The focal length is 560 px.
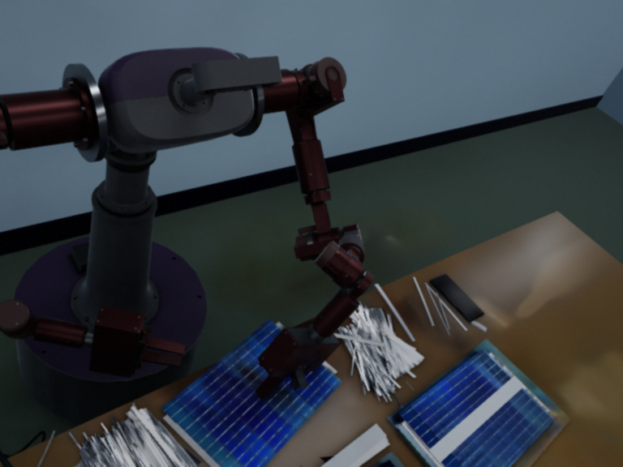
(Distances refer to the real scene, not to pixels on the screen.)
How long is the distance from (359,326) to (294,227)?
1.36 metres

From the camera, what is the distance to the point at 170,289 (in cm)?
177.5

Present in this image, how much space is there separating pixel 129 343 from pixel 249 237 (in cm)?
144.7

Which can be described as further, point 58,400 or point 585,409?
point 58,400

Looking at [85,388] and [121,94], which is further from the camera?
[85,388]

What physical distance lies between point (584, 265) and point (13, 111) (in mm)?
1630

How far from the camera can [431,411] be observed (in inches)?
46.08

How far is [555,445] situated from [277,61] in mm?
1009

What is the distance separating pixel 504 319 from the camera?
58.21 inches

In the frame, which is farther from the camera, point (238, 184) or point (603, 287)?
point (238, 184)

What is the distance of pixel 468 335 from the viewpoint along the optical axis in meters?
1.40

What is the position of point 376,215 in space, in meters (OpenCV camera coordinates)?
(0.336, -0.094, 2.872)

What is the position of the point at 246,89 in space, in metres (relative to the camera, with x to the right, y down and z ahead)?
(-0.109, -0.239, 0.921)

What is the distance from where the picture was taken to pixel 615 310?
5.398ft

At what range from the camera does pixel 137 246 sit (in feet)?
4.75

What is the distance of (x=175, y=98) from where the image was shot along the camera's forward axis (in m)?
1.00

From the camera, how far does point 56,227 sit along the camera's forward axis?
2.10 meters
